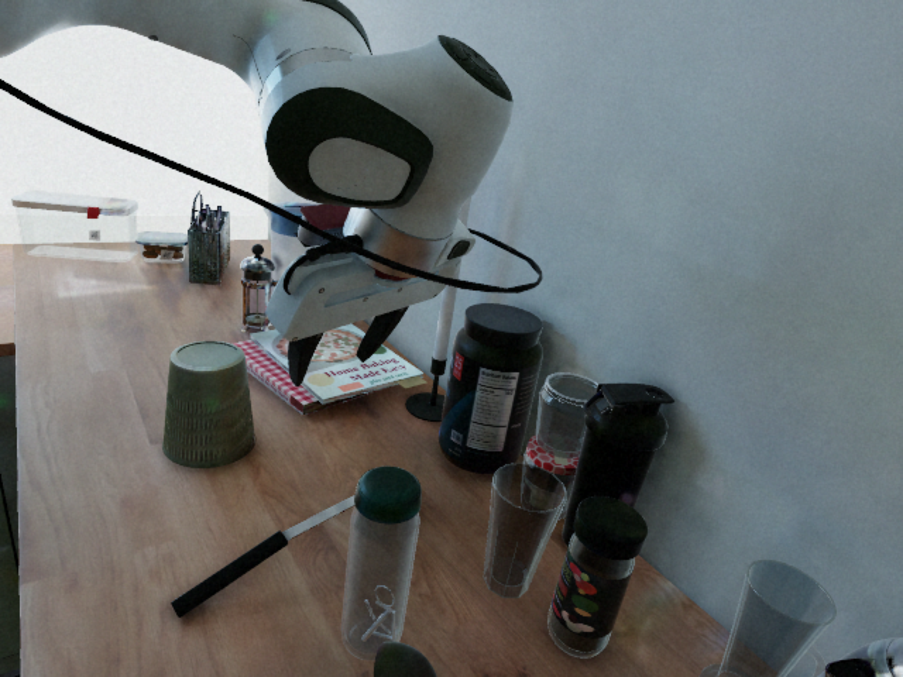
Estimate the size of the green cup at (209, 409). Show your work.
True size ~ 17.5 cm
Edges: (209, 341), (209, 467)
Apparent size = 467 - 341 = 126 px
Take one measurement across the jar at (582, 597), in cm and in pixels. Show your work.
True size ~ 6.5 cm
Edges: (554, 588), (619, 609)
Apparent size = sqrt((619 - 554)**2 + (609 - 588)**2) = 68 px
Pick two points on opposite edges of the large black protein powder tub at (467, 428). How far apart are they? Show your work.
True size ~ 12.6 cm
Edges: (444, 396), (530, 410)
Apparent size = sqrt((530 - 444)**2 + (410 - 396)**2) = 87 px
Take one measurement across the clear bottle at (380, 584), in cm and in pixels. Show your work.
True size ~ 5.8 cm
Edges: (346, 582), (408, 587)
Apparent size = sqrt((408 - 346)**2 + (587 - 582)**2) = 62 px
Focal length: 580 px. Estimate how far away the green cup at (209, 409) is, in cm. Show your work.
Depth = focal length * true size / apparent size = 580 * 17.5 / 126 = 80.6 cm
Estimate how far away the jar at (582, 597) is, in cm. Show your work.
Depth = focal length * true size / apparent size = 580 * 6.5 / 68 = 55.4 cm
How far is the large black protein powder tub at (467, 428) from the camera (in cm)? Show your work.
Depth = focal length * true size / apparent size = 580 * 12.6 / 87 = 84.0 cm
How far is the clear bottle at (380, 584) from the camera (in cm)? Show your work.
Depth = focal length * true size / apparent size = 580 * 5.8 / 62 = 54.3 cm
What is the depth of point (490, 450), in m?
0.834
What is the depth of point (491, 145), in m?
0.429
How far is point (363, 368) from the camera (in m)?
1.049
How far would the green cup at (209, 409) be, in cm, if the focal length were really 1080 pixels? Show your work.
Depth = focal length * true size / apparent size = 1080 * 17.5 / 126 = 150.0 cm
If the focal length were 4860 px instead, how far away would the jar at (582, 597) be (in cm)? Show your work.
Depth = focal length * true size / apparent size = 4860 * 6.5 / 68 = 464.6 cm
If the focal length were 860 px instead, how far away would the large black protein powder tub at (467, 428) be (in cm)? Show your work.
Depth = focal length * true size / apparent size = 860 * 12.6 / 87 = 124.6 cm
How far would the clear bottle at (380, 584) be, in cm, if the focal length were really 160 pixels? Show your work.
Depth = focal length * true size / apparent size = 160 * 5.8 / 62 = 15.0 cm
